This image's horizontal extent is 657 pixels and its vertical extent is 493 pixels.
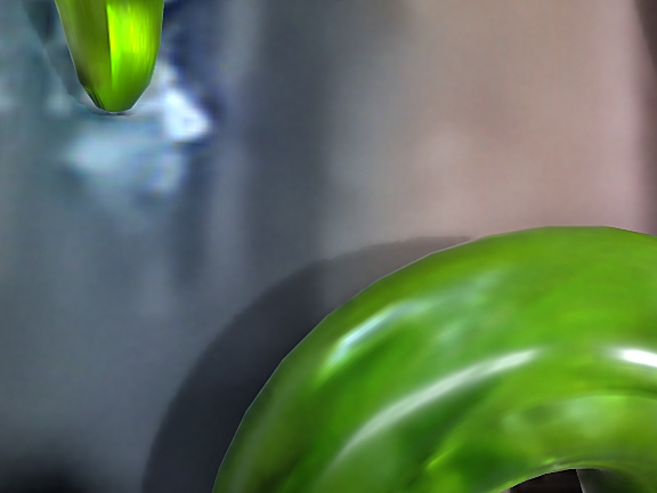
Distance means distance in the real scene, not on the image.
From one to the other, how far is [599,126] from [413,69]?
0.036m

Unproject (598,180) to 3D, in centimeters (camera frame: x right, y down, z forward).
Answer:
(4.9, -1.2, 18.0)

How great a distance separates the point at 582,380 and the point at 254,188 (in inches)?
2.79

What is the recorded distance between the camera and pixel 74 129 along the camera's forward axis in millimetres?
174

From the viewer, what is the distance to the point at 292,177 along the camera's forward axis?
0.176 meters

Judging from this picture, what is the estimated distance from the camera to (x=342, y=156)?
17.7 cm

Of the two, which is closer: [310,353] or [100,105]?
[310,353]

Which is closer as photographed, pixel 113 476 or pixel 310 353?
pixel 310 353

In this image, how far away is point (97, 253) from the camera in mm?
171

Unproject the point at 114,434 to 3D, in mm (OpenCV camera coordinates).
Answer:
(-36, 32, 166)

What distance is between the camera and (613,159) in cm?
18.1

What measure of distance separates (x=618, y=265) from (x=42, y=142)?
10.0cm

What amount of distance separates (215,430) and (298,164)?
49 mm

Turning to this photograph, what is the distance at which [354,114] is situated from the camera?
17.8 cm

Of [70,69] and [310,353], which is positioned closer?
[310,353]

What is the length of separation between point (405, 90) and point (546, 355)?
6.8cm

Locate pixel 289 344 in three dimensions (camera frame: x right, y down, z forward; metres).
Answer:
(-0.007, 0.017, 0.171)

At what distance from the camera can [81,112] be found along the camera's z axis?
0.573ft

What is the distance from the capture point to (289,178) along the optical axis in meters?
0.175

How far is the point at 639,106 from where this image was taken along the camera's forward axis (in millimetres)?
183

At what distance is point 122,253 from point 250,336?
2.6 cm
